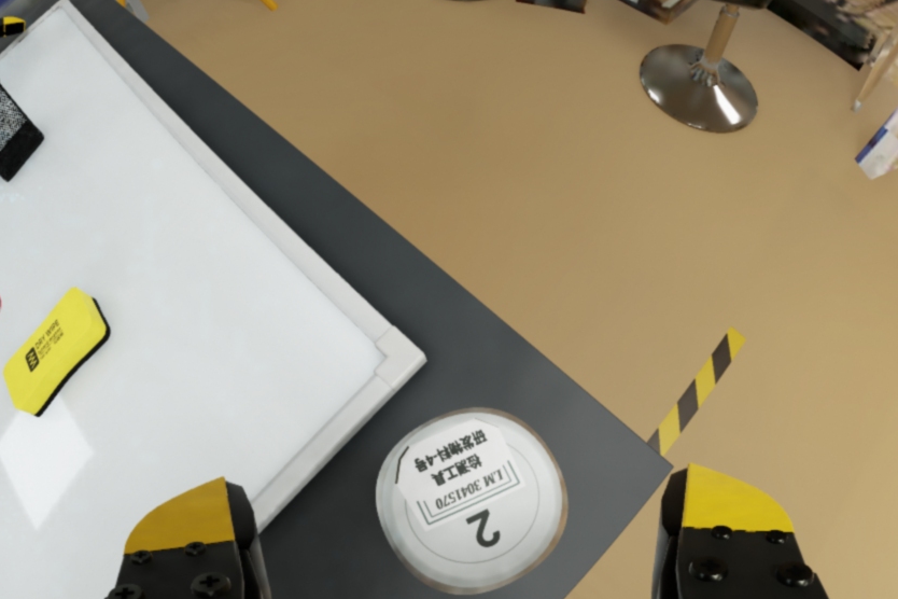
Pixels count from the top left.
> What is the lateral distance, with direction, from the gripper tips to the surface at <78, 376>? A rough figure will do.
31 cm to the left
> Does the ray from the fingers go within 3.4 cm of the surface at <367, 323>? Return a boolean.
false
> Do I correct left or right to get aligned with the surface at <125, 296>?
left
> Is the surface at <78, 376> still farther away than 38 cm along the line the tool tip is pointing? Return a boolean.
false
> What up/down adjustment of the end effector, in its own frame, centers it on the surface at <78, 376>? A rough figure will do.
4 cm down
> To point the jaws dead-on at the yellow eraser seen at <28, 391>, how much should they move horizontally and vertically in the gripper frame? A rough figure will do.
35 cm to the left / 4 cm down
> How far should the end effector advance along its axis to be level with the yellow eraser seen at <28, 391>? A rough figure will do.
21 cm
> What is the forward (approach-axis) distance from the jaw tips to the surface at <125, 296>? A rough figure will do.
27 cm
